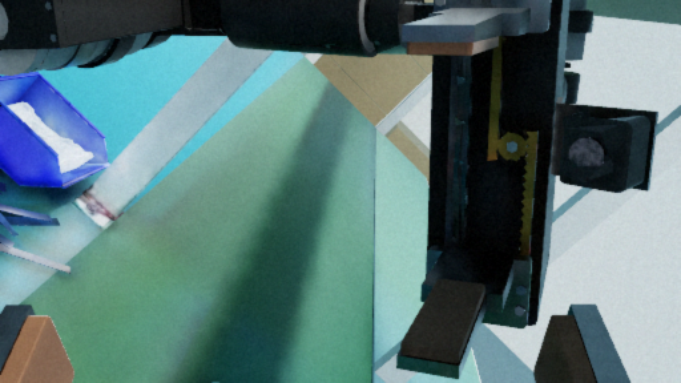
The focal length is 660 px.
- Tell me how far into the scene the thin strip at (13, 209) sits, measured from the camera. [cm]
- Around 54.2 centimeters.
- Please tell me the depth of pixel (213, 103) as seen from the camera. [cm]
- About 61.2 centimeters.
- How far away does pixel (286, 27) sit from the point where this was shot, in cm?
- The camera is 46.6 centimeters from pixel (286, 27).
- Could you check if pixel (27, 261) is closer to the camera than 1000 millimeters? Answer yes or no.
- Yes
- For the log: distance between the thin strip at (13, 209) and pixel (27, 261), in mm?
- I'd say 50 millimeters.
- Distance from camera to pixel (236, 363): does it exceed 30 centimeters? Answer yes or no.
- Yes
